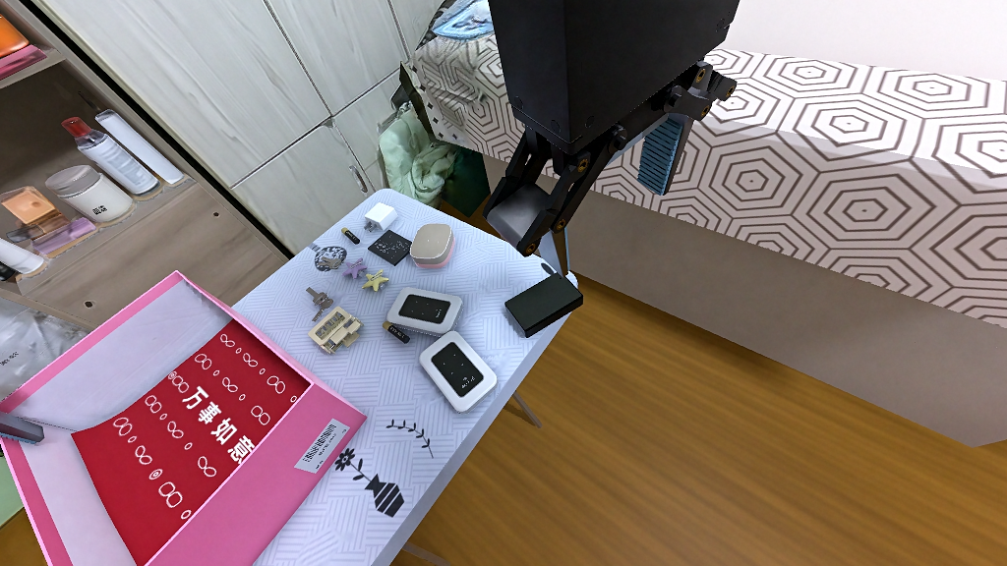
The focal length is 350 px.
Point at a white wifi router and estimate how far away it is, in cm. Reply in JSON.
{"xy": [461, 389], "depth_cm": 38.7}
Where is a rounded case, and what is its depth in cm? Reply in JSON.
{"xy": [433, 242], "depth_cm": 51.0}
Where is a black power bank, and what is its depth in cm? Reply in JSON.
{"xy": [539, 297], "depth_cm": 43.7}
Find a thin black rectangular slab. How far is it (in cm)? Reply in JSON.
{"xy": [388, 250], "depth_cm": 54.6}
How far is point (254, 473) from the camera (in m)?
0.295
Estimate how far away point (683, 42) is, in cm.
13.9
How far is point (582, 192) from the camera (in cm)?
17.2
